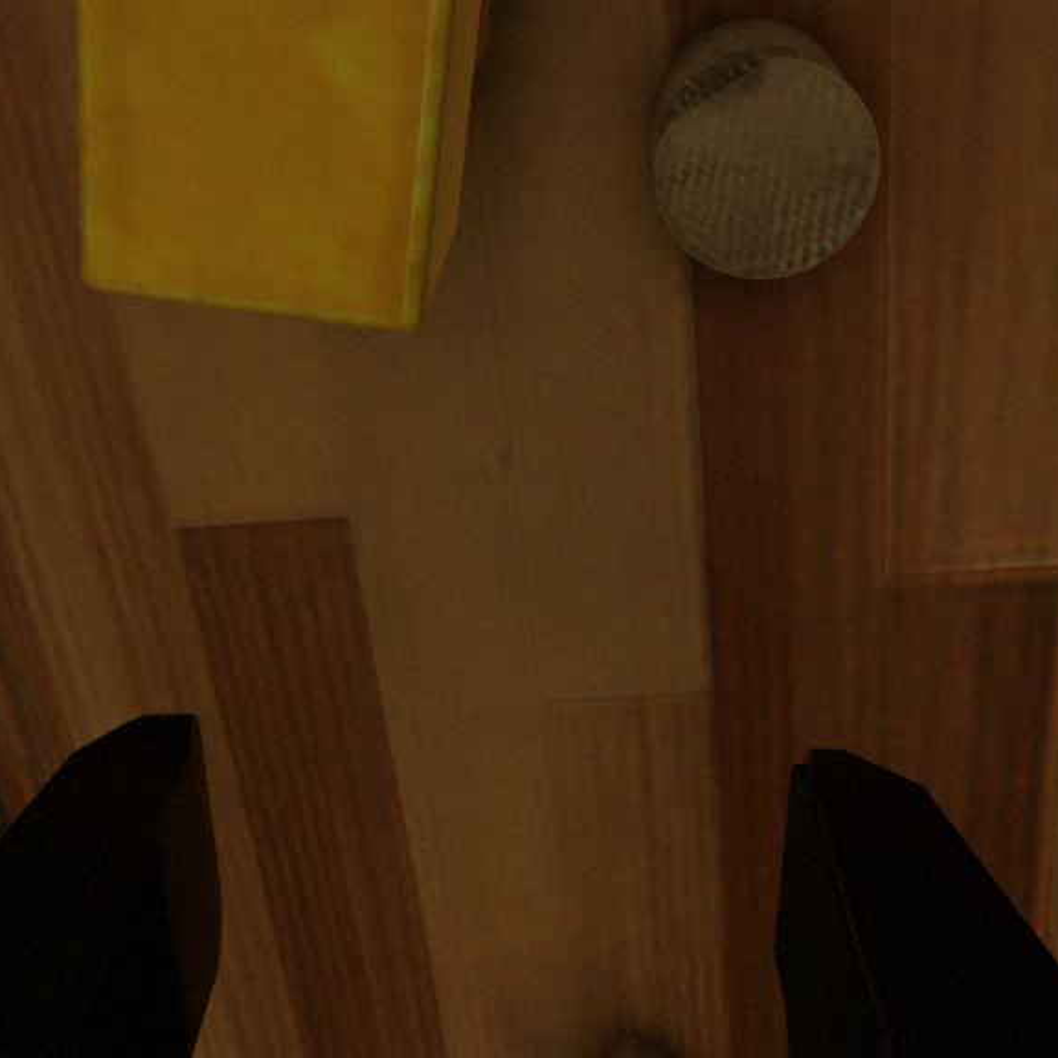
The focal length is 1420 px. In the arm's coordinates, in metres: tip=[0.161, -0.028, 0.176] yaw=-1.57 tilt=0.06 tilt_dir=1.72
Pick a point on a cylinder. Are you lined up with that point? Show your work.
Cylinder: at (731, 182)
Going straight down, the gripper lands at: (549, 390)
Offset right in the image: about 0.024 m
Offset up in the image: about 0.041 m
Image right, in the arm's axes = (cos(yaw), sin(yaw)) = (cos(-1.57), sin(-1.57)) = (0.001, -1.000)
Image up, in the arm's axes = (-sin(yaw), cos(yaw)) = (1.000, 0.001)
Move = offset right * image right + offset up * image up = 0.024 * (0.001, -1.000) + 0.041 * (1.000, 0.001) = (0.041, -0.024) m
New position = tip + move = (0.161, -0.028) + (0.041, -0.024) = (0.202, -0.052) m
Distance to move = sqrt(0.041^2 + (-0.024)^2) = 0.048 m
Lined up (within 0.02 m)? 0.048 >= 0.02, so no
